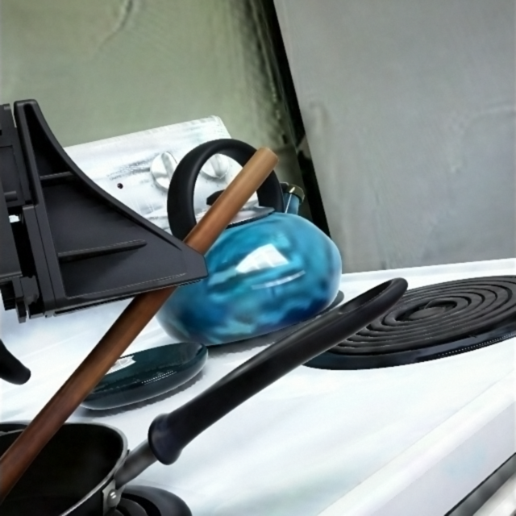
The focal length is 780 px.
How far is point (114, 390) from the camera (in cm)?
63.3
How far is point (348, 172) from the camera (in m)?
1.215
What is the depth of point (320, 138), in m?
1.237
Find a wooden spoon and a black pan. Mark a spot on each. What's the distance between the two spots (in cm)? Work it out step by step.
Wooden spoon: pixel (110, 347), depth ≈ 38.6 cm
Black pan: pixel (74, 485), depth ≈ 45.4 cm
Gap in the image plane ≈ 9.4 cm
Depth gap = 45.4 − 38.6 = 6.8 cm
Total distance = √(gap in the image plane² + depth gap²) = √(9.4² + 6.8²) = 11.6 cm
